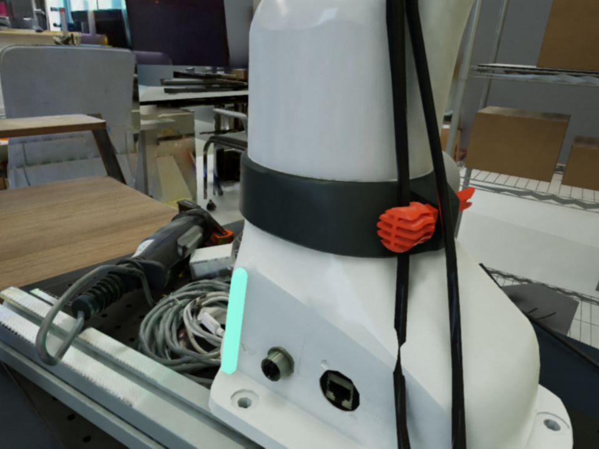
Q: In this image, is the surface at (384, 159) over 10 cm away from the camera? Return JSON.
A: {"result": true}
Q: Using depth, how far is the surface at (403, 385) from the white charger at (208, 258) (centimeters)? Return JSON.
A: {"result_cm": 32}
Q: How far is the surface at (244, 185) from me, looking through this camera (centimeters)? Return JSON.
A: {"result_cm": 25}
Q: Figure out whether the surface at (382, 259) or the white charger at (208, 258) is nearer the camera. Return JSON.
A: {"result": "surface at (382, 259)"}
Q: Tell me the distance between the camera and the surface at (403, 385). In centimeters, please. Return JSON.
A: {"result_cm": 20}
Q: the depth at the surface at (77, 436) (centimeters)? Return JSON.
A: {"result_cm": 29}
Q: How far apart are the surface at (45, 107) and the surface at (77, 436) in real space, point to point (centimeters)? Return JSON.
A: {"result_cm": 142}
